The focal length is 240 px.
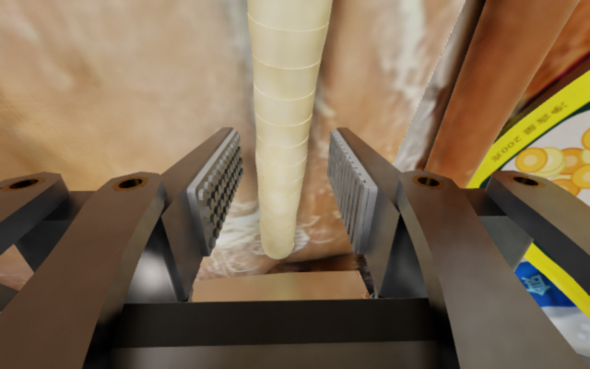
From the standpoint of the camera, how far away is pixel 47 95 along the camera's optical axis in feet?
0.321

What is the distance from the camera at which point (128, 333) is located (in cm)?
2.6

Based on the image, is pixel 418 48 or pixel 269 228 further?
pixel 269 228

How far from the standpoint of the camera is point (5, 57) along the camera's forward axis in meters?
0.087

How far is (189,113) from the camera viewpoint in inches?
4.33

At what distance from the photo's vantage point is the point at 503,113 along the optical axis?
118 millimetres

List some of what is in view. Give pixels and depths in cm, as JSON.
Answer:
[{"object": "long dough roll", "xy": [282, 172], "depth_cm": 11.1}]

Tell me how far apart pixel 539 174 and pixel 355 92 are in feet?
0.449

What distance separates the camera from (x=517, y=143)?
6.06 inches

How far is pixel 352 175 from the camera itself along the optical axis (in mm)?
70

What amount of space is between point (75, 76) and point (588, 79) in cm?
24.5

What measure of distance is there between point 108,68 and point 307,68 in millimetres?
78

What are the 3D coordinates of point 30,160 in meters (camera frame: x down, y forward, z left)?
(-0.012, 0.121, 0.134)

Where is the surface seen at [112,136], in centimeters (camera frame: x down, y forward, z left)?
(-2.3, 11.5, 8.9)

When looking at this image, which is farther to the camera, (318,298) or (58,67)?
(318,298)

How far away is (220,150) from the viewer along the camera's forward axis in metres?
0.080

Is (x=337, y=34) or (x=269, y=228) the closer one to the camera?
(x=337, y=34)

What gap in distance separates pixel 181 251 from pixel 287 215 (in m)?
0.089
